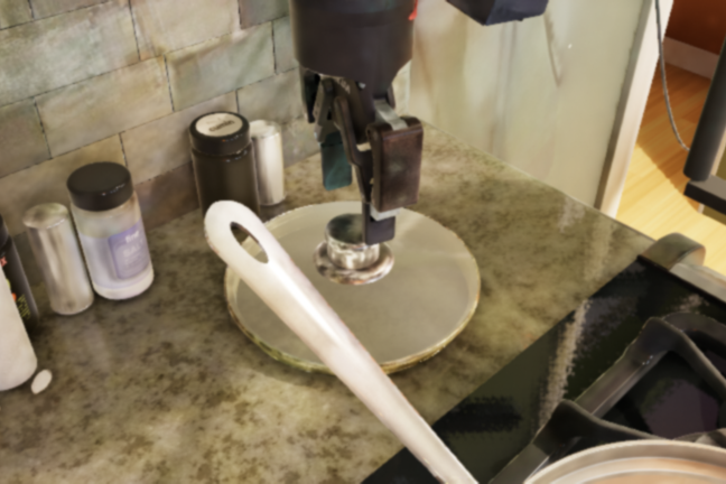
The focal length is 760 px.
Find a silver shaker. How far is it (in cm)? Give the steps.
Position in the image: (74, 281)
Edges: (41, 204), (77, 312)
Apparent span = sqrt((77 - 41)^2 + (312 - 204)^2) = 114 px
True span: about 8.5 cm
Distance from the camera = focal length * true span / apparent span = 760 * 8.5 / 114 = 56.7 cm
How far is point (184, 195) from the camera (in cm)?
64.4
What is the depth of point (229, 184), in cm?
60.8
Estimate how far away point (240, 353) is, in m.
0.531
